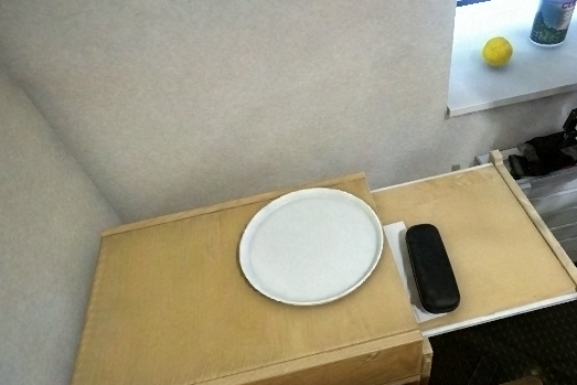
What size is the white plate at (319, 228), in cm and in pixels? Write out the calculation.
True span: about 26.5 cm
Edges: (239, 246), (382, 246)
Span in the image = 382 - 239 = 143 px
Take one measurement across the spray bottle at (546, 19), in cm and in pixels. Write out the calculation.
True span: about 8.4 cm
Edges: (534, 17), (569, 25)
Span in the image = sqrt((569 - 534)^2 + (25 - 17)^2) = 36 px
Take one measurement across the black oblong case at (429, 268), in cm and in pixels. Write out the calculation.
True span: about 6.5 cm
Edges: (413, 273), (449, 263)
Span in the image = sqrt((449 - 413)^2 + (273 - 263)^2) = 37 px
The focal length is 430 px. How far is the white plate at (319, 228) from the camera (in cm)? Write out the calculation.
Depth = focal length * true span / span in the image = 430 * 26.5 / 143 = 79.7 cm
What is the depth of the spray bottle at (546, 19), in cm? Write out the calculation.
Depth = focal length * true span / span in the image = 430 * 8.4 / 36 = 100.3 cm
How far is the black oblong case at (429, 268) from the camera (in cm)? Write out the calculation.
Depth = focal length * true span / span in the image = 430 * 6.5 / 37 = 75.5 cm
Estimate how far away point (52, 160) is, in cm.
77.8
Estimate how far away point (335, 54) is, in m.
0.808
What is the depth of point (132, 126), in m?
0.829
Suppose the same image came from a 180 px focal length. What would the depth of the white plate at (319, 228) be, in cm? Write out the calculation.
Depth = focal length * true span / span in the image = 180 * 26.5 / 143 = 33.4 cm
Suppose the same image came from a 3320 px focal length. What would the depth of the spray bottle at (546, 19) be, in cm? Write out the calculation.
Depth = focal length * true span / span in the image = 3320 * 8.4 / 36 = 774.7 cm
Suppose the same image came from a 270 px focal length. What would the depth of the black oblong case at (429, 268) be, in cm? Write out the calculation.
Depth = focal length * true span / span in the image = 270 * 6.5 / 37 = 47.4 cm
